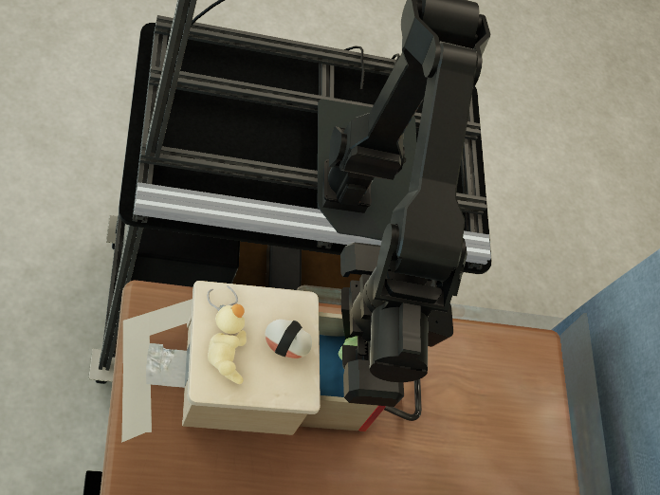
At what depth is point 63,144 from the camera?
217.5cm

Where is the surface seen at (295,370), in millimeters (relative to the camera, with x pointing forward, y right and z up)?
(1217, -39, -140)

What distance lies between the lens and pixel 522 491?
1.332m

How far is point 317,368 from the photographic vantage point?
1226 millimetres

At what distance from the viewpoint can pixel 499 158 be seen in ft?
8.102

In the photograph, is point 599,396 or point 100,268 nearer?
point 599,396

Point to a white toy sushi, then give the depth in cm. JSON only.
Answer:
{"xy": [285, 345], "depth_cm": 119.4}

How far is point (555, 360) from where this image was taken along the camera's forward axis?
4.724ft

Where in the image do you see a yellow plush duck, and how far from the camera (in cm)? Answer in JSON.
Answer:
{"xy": [225, 346], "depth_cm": 117.9}

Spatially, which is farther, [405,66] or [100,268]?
[100,268]

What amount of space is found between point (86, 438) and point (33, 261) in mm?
366

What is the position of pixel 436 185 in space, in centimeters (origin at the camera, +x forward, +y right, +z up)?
(102.6, 10.3, 6.0)

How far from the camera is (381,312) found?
1052mm

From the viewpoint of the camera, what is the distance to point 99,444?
74.60 inches

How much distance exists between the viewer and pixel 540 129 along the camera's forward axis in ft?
8.366

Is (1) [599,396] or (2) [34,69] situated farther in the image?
(2) [34,69]

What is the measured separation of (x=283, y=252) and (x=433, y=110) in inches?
37.45

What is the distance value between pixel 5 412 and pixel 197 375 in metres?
0.827

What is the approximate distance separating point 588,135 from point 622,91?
197mm
